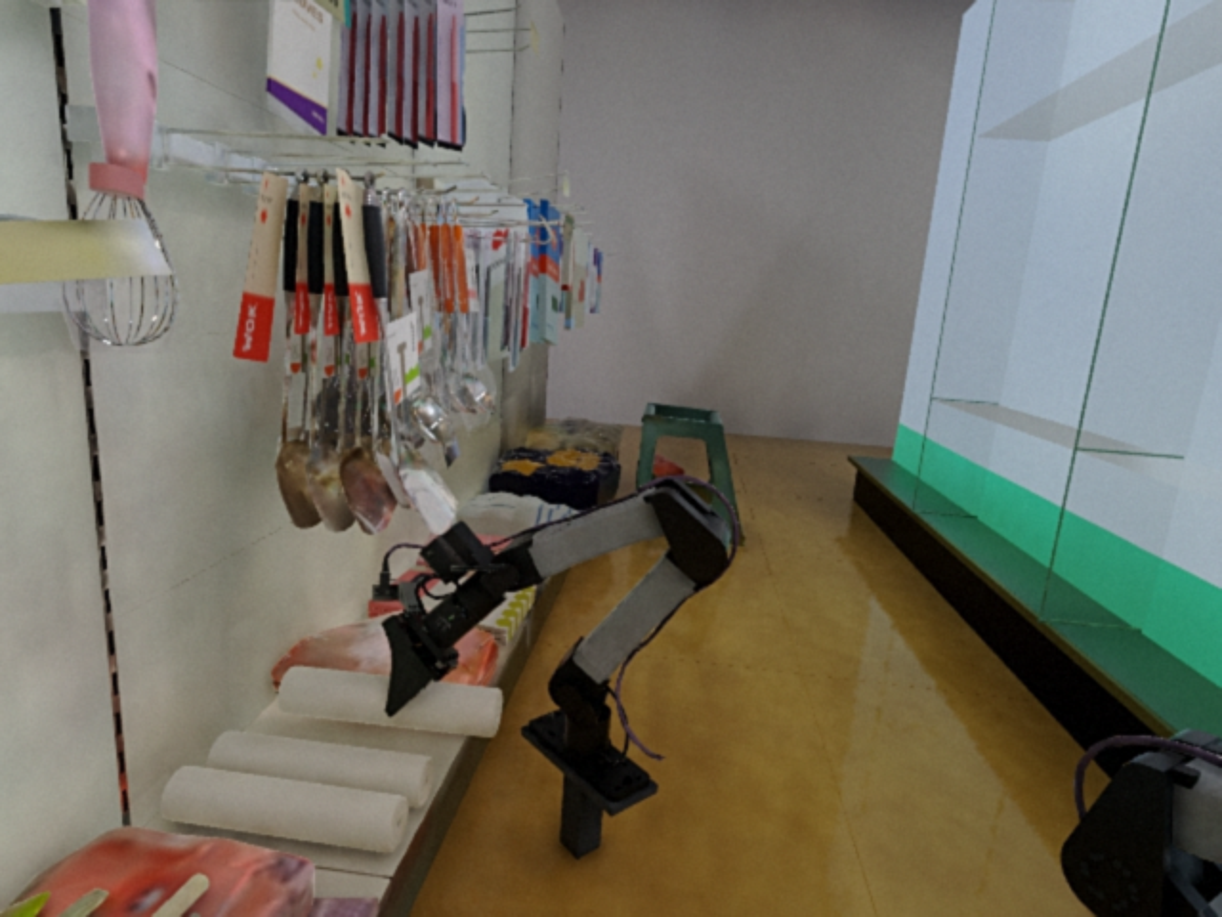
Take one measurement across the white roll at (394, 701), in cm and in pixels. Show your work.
Actual size ≈ 29.3 cm
Edges: (278, 688), (499, 713)
Size in pixels = √((499 − 278)² + (713 − 688)²) = 222 px
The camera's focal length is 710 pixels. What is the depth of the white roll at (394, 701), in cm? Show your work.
Depth = focal length × actual size ÷ size in pixels = 710 × 29.3 ÷ 222 = 93.7 cm
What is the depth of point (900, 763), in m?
1.265
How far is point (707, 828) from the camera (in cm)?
107.2
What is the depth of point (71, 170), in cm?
68.1
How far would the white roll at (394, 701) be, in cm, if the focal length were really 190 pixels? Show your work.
Depth = focal length × actual size ÷ size in pixels = 190 × 29.3 ÷ 222 = 25.1 cm
